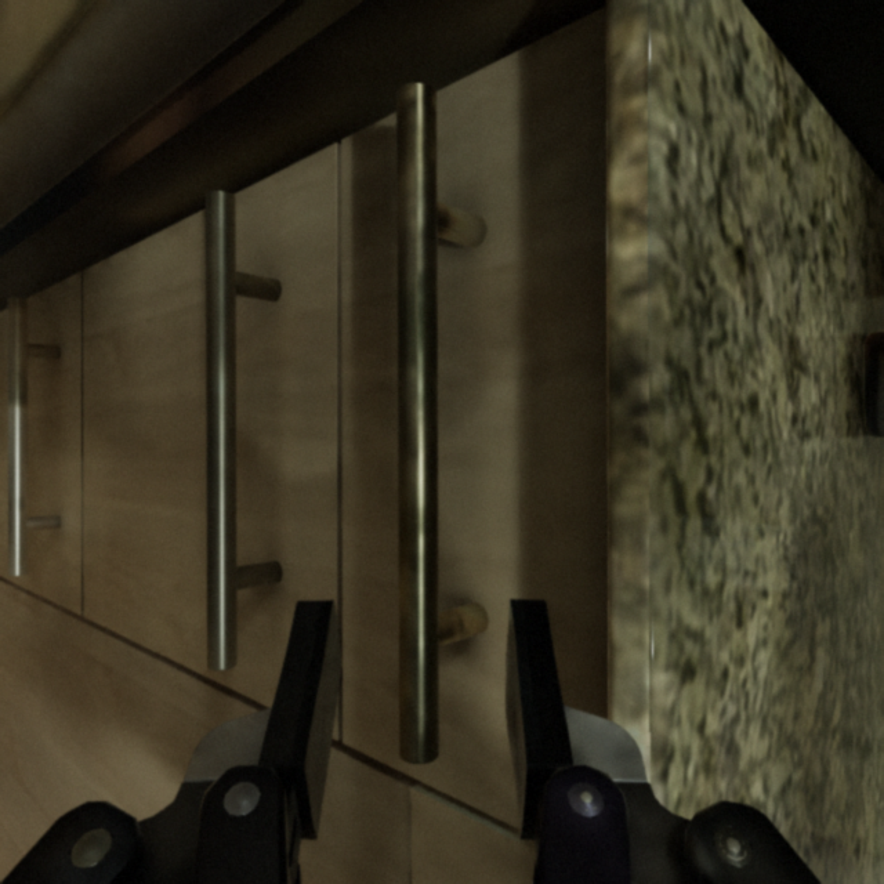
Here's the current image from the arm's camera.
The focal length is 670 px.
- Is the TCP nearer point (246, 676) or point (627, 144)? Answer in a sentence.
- Point (627, 144), it's closer.
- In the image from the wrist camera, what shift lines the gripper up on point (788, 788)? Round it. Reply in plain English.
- 12 cm right and 10 cm down to line up with point (788, 788).
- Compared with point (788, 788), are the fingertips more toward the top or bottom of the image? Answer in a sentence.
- The fingertips are closer to the top edge than point (788, 788).
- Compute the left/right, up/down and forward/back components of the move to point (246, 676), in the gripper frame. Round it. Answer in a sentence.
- Measured from the fingertips in gripper coordinates, point (246, 676) lies 9 cm left, 16 cm down and 12 cm forward.
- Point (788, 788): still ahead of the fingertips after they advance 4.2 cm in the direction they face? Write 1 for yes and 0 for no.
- 0
